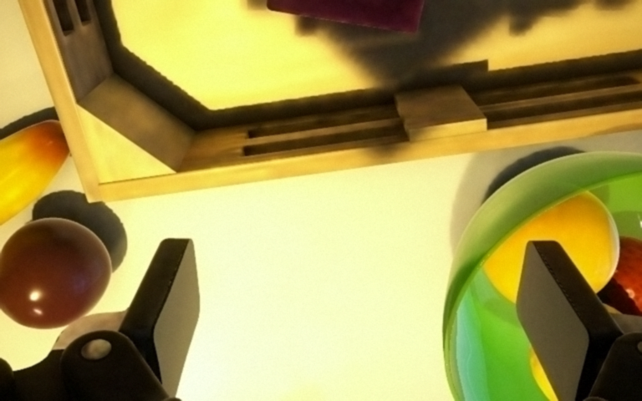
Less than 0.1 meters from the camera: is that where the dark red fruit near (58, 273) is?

No.

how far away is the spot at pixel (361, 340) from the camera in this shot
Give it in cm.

35.0 centimeters.

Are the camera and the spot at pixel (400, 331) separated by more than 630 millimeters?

No.

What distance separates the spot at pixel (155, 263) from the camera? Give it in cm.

12.9 centimeters.

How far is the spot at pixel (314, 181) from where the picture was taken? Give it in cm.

30.5 centimeters.

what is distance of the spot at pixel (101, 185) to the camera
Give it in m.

0.245 meters.

